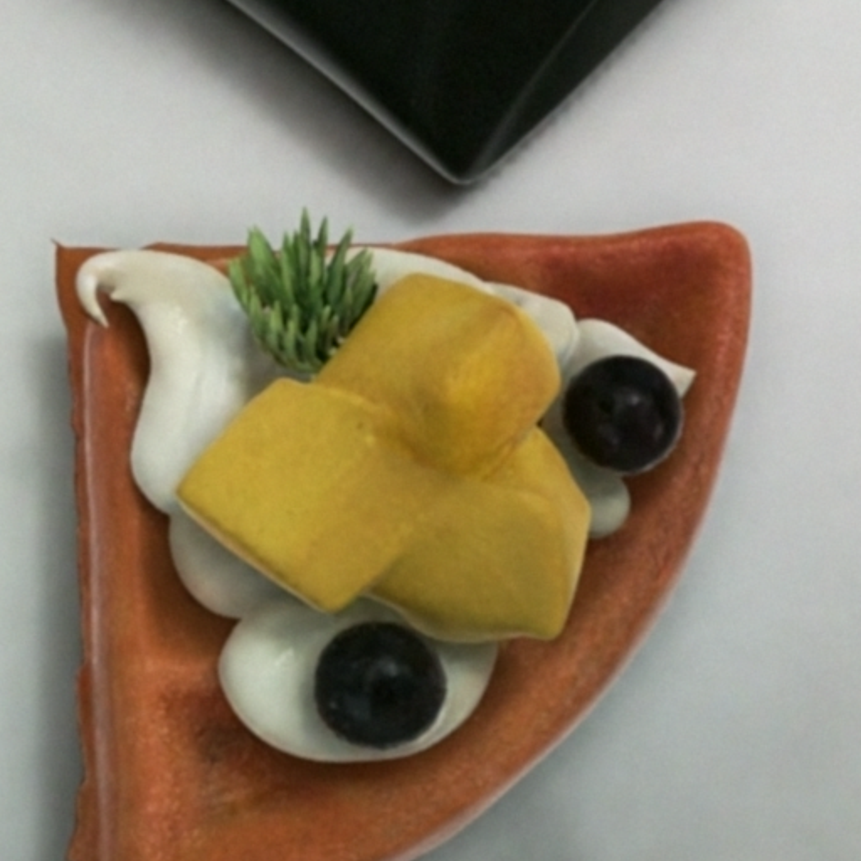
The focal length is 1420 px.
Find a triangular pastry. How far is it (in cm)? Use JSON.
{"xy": [269, 735], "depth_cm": 14.9}
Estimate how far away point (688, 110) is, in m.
0.205
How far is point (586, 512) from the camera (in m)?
0.146
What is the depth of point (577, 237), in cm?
16.3
